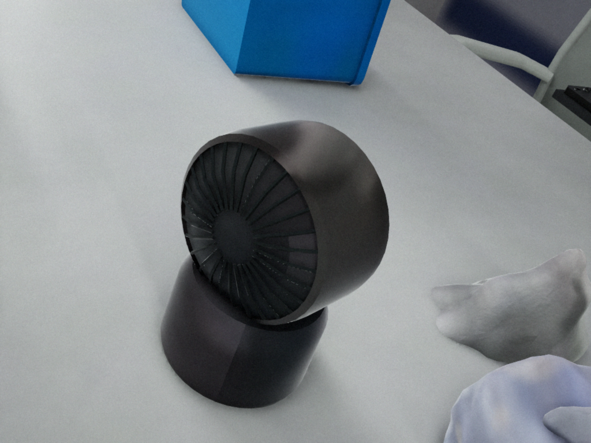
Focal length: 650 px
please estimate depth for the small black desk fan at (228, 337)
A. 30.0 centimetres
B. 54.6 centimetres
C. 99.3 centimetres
A
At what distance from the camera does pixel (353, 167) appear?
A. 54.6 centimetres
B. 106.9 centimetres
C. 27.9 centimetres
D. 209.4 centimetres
C
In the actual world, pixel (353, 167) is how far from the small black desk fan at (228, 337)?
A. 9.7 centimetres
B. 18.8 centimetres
A
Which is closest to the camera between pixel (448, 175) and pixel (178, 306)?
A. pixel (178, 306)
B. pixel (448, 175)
A
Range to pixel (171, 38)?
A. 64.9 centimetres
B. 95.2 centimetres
A
